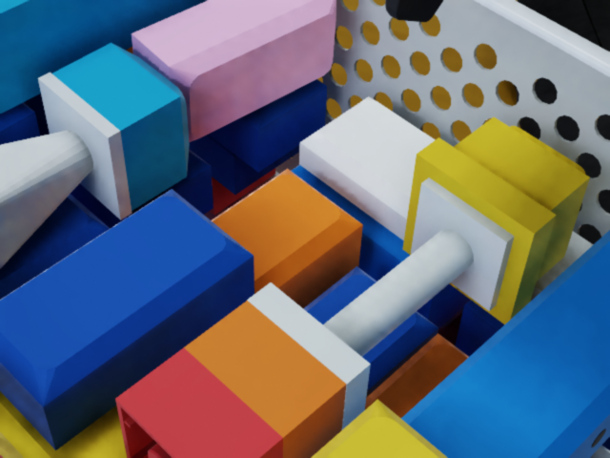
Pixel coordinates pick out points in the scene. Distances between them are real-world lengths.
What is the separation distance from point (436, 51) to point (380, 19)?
0.02 m

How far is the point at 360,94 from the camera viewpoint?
36.4cm

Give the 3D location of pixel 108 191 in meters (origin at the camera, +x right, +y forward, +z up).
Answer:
(-0.056, 0.302, 0.011)

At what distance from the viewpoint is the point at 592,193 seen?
31.3 cm

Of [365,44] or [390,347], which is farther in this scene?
[365,44]

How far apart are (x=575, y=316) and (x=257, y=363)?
3.10 inches

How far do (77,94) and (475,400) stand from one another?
0.453 ft

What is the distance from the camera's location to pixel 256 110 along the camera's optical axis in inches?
13.50

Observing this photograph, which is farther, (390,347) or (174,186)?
(174,186)

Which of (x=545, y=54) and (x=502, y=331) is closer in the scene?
(x=502, y=331)

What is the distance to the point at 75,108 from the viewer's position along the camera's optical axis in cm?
29.0

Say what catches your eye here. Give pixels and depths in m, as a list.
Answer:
- toy block [115,156]: 0.289 m

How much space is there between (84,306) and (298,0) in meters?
0.13

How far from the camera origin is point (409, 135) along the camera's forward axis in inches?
13.03

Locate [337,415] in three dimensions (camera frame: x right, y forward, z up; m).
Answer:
(0.007, 0.238, -0.042)

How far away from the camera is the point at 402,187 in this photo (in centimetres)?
31.6

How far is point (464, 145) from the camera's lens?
0.925ft

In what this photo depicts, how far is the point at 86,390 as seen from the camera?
24.9 cm
